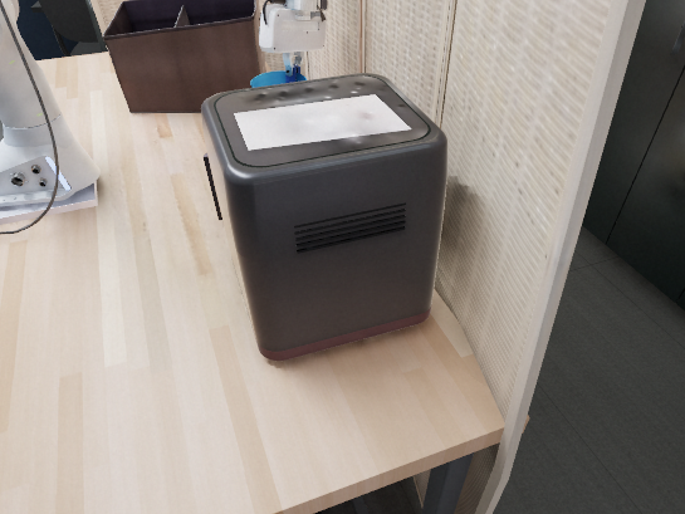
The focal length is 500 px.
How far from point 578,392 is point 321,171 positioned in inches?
56.31

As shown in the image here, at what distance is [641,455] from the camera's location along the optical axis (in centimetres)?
141.9

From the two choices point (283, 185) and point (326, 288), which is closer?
point (283, 185)

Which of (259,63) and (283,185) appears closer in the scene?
(283,185)

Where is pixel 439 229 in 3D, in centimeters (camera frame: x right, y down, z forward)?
(13.9, -3.3, 71.0)

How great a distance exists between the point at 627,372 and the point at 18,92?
1886 mm

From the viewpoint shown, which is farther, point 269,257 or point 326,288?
point 326,288

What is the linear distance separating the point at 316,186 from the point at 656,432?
59.20 inches

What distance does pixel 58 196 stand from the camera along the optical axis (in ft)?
3.632

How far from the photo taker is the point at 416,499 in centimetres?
133.7

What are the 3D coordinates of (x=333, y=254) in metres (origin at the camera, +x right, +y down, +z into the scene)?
(-0.010, 0.002, 0.667)

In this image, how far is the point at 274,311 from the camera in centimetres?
69.2

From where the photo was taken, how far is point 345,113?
69.4 centimetres

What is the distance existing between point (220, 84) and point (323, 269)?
95.0 centimetres

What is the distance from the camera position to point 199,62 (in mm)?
1412

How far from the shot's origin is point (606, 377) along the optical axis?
5.443 ft

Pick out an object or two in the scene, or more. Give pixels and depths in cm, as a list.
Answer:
- dark grey box (353, 275): 70.1 cm
- flat white rectangle (283, 130): 66.0 cm

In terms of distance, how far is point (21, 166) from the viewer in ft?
3.551
